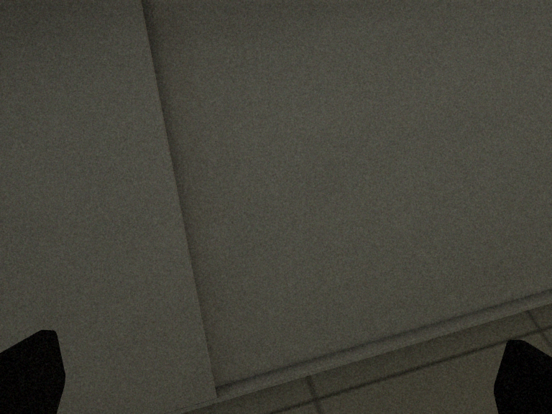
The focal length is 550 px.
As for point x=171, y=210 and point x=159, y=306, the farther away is point x=159, y=306.
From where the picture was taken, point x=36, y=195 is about 43.8 centimetres away.
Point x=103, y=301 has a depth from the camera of 58.0 centimetres.
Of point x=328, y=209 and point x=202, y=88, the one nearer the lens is point x=202, y=88.
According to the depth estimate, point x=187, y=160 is 48.5 centimetres from the camera.
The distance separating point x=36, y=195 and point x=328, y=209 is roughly 30.3 centimetres.
